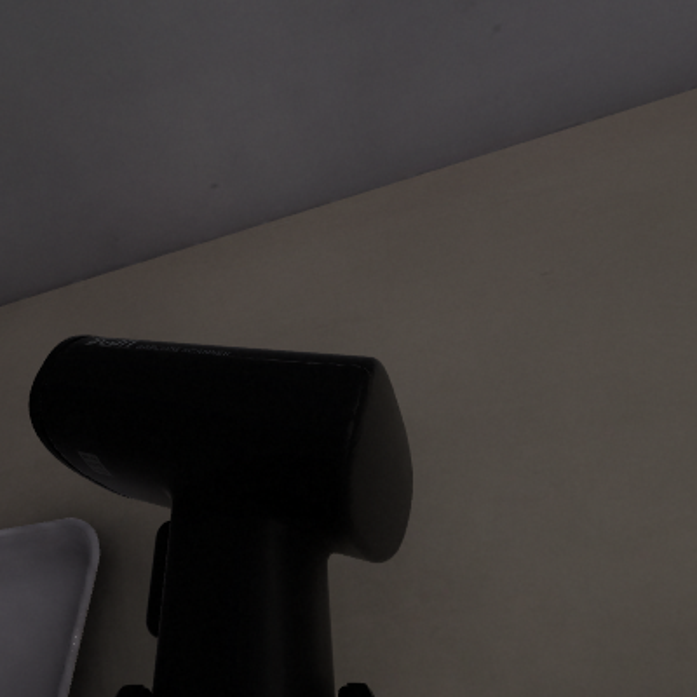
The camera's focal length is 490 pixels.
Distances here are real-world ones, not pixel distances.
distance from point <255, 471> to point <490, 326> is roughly 210 millimeters
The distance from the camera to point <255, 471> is 97 millimeters.
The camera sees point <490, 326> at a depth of 282 millimeters.
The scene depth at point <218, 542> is 100 millimeters.
